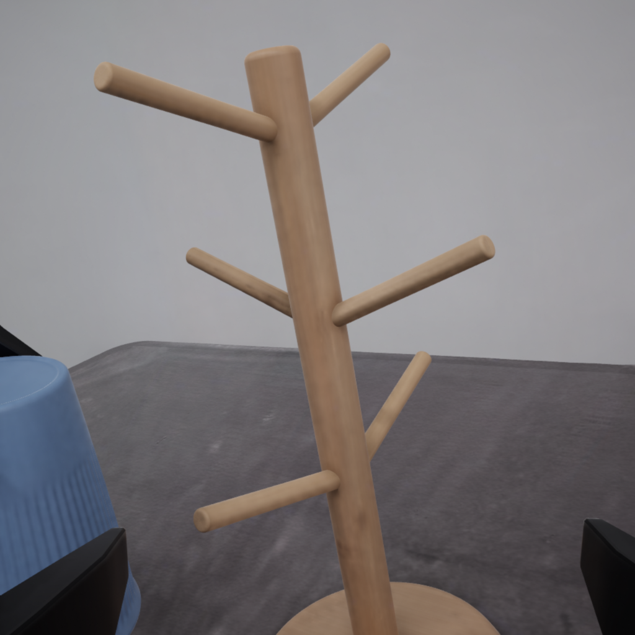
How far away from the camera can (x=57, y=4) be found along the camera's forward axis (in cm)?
100.8

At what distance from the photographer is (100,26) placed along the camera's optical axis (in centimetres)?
97.8

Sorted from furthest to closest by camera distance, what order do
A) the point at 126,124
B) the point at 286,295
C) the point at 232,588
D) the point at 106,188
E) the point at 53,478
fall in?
the point at 106,188
the point at 126,124
the point at 232,588
the point at 286,295
the point at 53,478

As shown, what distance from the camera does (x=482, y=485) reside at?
562 mm

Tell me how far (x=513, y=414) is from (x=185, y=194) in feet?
1.858

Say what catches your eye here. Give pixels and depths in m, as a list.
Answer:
- wooden cup rack (438, 614): 0.414 m

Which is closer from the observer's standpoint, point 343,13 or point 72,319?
point 343,13

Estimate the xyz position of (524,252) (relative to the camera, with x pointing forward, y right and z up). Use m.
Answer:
(0.756, 0.224, 0.071)

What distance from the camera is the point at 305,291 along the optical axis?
0.313 metres

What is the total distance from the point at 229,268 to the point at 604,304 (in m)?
0.505

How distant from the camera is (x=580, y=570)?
0.448 m

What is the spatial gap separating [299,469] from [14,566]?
41.4cm

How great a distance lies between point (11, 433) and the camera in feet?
0.766

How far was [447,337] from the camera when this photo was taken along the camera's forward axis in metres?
0.842

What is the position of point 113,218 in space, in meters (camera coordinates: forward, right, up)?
(1.095, -0.320, 0.155)

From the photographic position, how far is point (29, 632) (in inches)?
3.68

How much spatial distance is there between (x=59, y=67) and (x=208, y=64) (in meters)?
0.294

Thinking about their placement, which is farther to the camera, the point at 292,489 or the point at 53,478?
the point at 292,489
